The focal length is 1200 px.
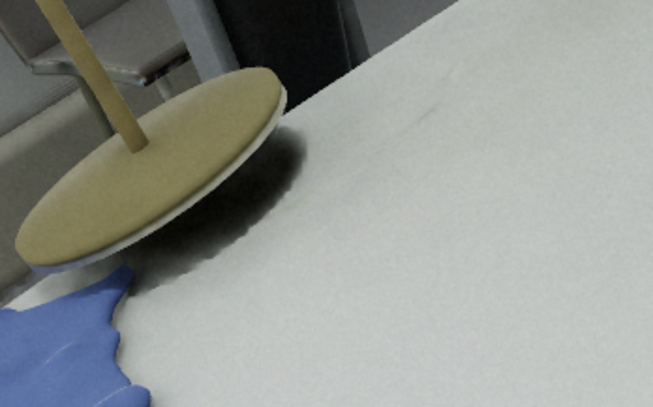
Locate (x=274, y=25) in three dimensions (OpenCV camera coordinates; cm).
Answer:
(-6.3, -21.8, 146.5)

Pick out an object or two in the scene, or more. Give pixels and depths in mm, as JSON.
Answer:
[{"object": "standard lamp", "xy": [205, 122], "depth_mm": 1056}]

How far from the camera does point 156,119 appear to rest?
1159 mm

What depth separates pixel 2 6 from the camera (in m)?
2.236

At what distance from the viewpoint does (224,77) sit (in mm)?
1167

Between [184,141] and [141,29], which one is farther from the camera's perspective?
[141,29]

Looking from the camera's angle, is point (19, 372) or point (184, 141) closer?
point (19, 372)

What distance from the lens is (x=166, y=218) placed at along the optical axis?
967 mm

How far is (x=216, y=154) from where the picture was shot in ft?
3.218

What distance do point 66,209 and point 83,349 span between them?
185mm

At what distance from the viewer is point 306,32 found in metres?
1.507

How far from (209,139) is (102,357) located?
211mm

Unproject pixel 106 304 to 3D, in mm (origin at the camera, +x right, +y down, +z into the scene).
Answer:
(-181, 83, 989)

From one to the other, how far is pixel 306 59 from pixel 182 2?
0.564 feet

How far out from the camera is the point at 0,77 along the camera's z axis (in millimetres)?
2579

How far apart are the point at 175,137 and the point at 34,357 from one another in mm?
227

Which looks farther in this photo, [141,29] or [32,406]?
[141,29]

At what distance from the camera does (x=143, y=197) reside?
3.234 feet
